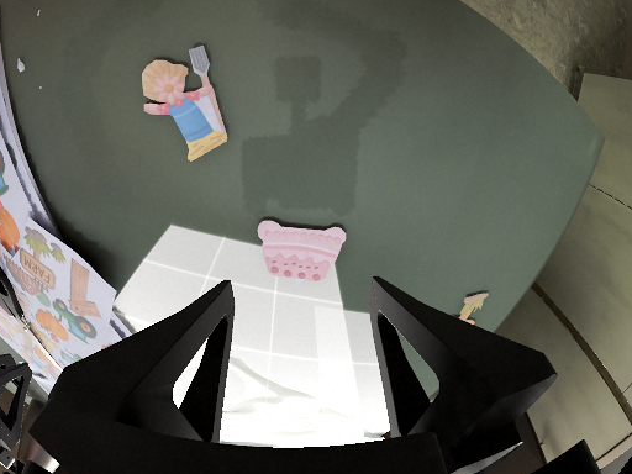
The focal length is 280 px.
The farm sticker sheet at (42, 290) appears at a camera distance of 153 millimetres.
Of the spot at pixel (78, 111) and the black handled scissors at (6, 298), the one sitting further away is the black handled scissors at (6, 298).
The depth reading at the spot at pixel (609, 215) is 579 millimetres.
